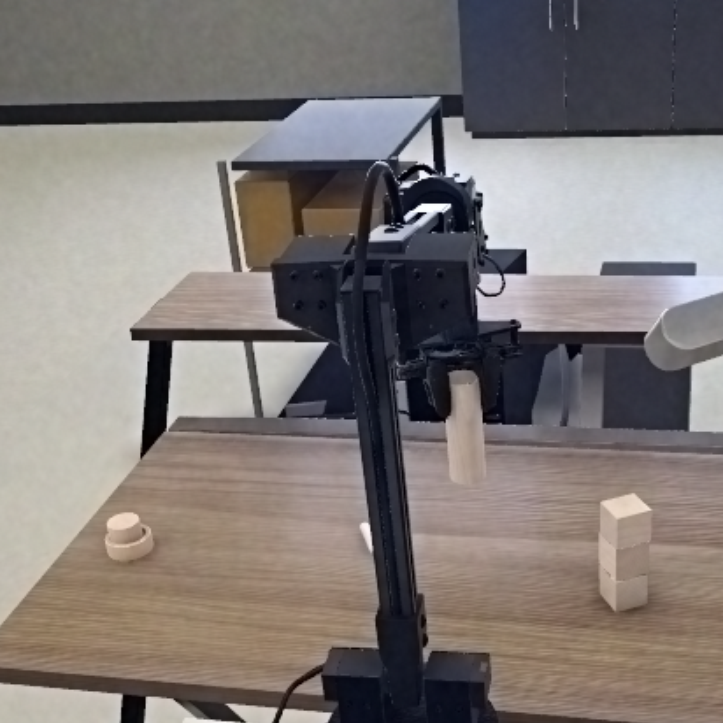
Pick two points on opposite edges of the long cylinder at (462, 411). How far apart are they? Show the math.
True size ≈ 9.4 cm
Edges: (460, 370), (468, 483)
Size in pixels = √((468 − 460)² + (483 − 370)²) = 113 px
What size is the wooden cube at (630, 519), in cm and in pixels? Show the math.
True size ≈ 4.2 cm
Edges: (600, 527), (650, 515)
Size in pixels = √((650 − 600)² + (527 − 515)²) = 51 px
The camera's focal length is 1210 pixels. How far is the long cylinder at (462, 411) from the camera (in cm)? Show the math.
Depth = focal length × true size / size in pixels = 1210 × 9.4 / 113 = 100.7 cm
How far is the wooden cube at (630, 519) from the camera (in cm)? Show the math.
Depth = focal length × true size / size in pixels = 1210 × 4.2 / 51 = 99.6 cm
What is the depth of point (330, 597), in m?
1.025
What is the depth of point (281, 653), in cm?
96.1
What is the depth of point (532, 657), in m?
0.936
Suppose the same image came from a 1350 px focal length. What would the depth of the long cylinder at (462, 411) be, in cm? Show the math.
Depth = focal length × true size / size in pixels = 1350 × 9.4 / 113 = 112.3 cm
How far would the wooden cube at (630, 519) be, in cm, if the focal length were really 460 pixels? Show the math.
Depth = focal length × true size / size in pixels = 460 × 4.2 / 51 = 37.9 cm
